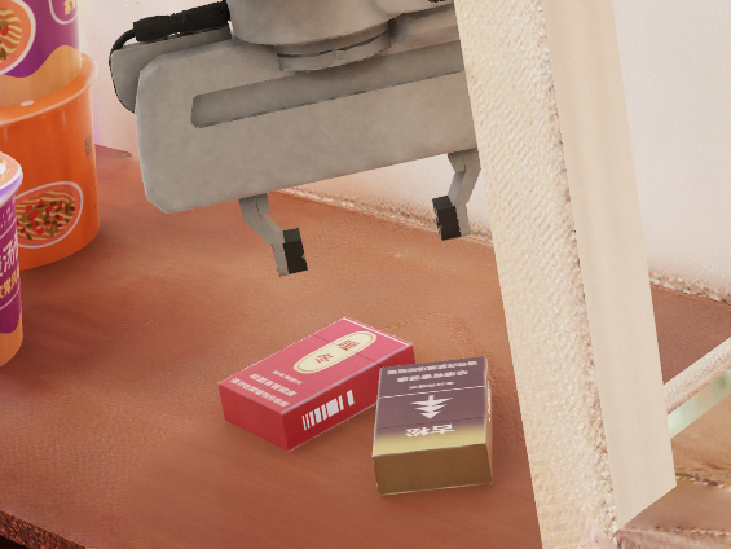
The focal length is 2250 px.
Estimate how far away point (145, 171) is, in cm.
105.1
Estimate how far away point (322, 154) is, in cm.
105.8
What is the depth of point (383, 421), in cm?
110.6
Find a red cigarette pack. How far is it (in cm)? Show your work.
Location: (339, 355)
Edges: (236, 425), (403, 339)
Apparent size = √((403 - 236)² + (425 - 339)²) = 188 px
Actual size ≈ 9.8 cm
Distance = focal length · actual size / apparent size = 2250 · 9.8 / 188 = 117.3 cm
